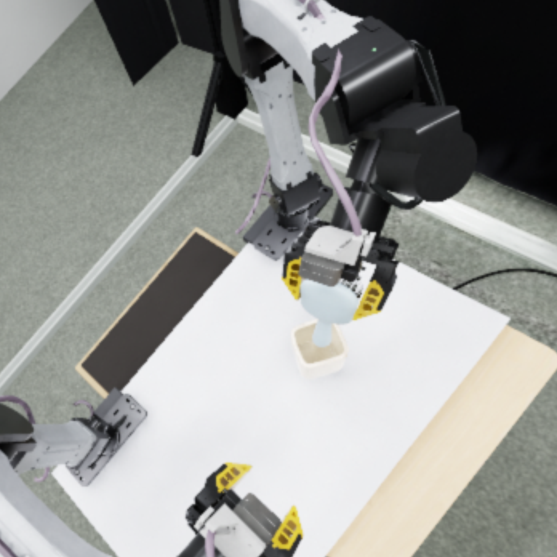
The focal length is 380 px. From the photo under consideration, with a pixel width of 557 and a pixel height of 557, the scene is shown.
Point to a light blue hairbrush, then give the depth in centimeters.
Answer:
[330,309], 50.4 centimeters

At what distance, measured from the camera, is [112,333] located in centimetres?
106.7

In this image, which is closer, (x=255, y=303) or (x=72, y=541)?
(x=72, y=541)

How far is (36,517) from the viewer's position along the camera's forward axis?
276 mm

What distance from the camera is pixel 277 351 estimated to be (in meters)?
0.783

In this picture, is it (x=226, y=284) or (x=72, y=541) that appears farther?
(x=226, y=284)

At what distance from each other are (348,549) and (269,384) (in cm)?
31.1

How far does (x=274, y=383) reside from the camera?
2.475ft

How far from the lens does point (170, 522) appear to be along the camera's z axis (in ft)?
2.105

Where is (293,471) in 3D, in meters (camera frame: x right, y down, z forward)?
(0.029, 0.352, 0.680)

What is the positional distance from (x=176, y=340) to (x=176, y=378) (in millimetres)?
86

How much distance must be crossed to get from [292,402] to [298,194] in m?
0.388

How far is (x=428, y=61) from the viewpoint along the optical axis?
16.71 inches

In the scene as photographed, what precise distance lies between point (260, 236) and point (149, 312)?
437 millimetres

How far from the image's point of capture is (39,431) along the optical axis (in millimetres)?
440

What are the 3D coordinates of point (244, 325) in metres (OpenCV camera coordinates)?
(-0.075, 0.101, 0.812)

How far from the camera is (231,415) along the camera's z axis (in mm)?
729

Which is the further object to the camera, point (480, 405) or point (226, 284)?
point (226, 284)
